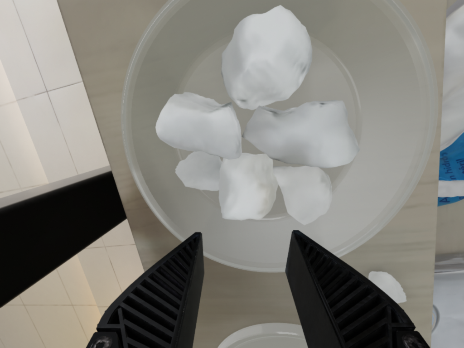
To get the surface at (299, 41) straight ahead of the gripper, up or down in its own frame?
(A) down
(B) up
(B) up

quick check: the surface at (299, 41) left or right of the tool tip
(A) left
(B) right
(B) right

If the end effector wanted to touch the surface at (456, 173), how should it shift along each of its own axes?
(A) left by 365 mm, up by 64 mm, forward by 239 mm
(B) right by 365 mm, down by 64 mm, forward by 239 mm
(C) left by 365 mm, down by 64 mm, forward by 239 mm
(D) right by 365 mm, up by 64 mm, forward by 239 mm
(B) right by 365 mm, down by 64 mm, forward by 239 mm

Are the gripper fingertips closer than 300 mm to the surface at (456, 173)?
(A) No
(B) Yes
(A) No

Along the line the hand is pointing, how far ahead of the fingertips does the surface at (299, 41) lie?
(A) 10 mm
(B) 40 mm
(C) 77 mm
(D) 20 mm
(B) 40 mm

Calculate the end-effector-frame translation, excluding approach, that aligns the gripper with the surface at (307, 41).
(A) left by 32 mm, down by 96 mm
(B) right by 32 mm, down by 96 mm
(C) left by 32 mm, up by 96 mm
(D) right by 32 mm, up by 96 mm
(D) right by 32 mm, up by 96 mm

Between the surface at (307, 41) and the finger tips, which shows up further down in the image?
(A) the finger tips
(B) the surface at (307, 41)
(A) the finger tips

